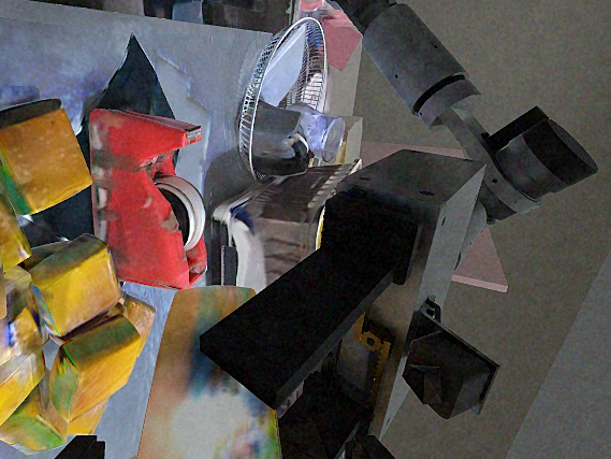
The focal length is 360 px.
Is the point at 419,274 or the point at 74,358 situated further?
the point at 74,358

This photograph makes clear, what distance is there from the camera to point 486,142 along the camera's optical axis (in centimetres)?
33.9

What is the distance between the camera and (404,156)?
21.6cm

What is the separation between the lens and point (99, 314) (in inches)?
12.55

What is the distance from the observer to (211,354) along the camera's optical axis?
103 millimetres

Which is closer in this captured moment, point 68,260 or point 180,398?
point 180,398

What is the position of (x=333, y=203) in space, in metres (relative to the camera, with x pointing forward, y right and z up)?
(0.158, 0.010, 0.011)

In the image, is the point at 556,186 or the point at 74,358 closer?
the point at 74,358

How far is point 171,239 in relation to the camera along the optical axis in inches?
14.43

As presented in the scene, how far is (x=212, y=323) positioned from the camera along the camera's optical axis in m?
0.118

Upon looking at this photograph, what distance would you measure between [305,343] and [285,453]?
0.087 metres

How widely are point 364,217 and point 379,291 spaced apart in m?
0.029

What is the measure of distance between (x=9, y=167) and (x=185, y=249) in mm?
200

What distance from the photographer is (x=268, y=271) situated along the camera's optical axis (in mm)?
654

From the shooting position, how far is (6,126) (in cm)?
23.0

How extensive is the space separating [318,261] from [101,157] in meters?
0.313

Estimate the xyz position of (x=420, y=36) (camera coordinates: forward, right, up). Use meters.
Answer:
(0.352, 0.099, 0.177)
